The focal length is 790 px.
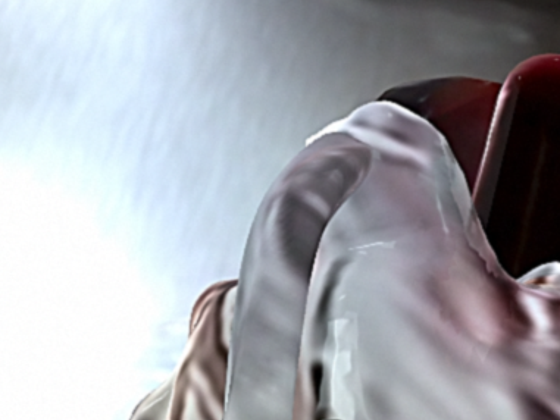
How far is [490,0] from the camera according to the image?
0.354m

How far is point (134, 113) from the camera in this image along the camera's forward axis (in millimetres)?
334

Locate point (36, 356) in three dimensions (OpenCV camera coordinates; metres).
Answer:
(-0.092, 0.055, 0.295)

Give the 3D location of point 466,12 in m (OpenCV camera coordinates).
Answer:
(0.082, -0.086, 0.352)

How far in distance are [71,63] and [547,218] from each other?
0.709 feet

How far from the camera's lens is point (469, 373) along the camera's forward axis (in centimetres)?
13.3

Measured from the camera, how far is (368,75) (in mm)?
340

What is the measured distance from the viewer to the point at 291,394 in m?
0.098

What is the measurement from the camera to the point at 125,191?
0.321 meters

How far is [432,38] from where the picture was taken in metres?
0.347

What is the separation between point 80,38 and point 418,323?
0.263m

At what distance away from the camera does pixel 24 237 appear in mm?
314

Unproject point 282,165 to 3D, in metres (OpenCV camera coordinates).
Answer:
(0.001, -0.018, 0.325)

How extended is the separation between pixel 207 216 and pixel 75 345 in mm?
72

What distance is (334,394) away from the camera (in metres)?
0.120
